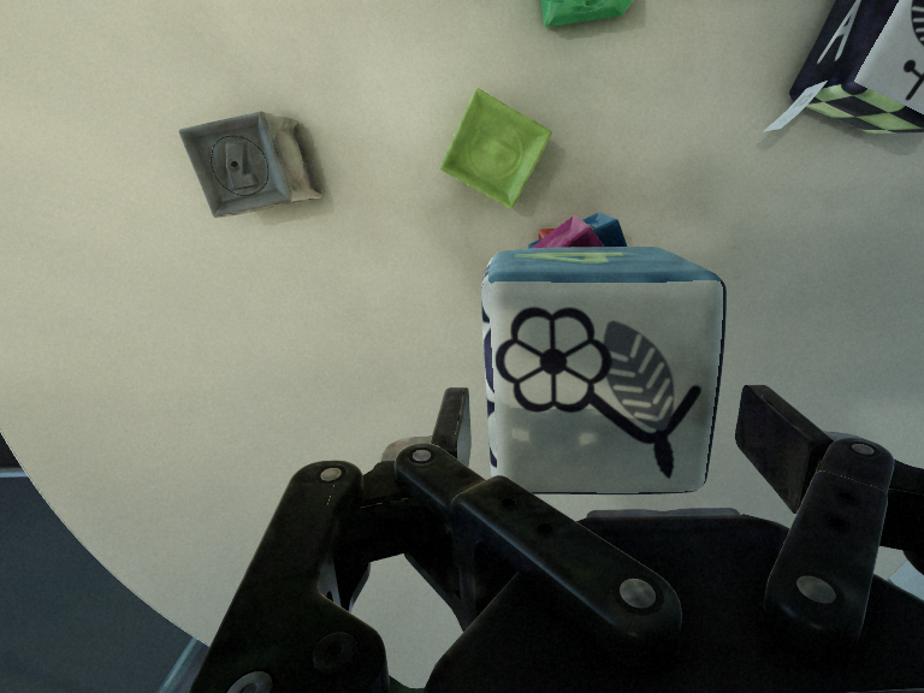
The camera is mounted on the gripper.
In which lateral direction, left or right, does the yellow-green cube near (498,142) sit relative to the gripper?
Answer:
Left.
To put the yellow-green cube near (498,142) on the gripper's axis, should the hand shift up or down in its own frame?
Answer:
Up.
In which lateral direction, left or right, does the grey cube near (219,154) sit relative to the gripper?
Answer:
Left.
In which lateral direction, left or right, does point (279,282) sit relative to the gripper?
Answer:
Left.
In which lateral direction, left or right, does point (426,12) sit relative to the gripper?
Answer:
Left.
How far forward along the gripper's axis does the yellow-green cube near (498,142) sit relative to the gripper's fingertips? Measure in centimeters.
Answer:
Approx. 18.6 centimeters.
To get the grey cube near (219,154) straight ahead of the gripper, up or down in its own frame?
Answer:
Up.
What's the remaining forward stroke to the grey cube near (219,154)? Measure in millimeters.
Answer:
Approx. 187 millimeters.
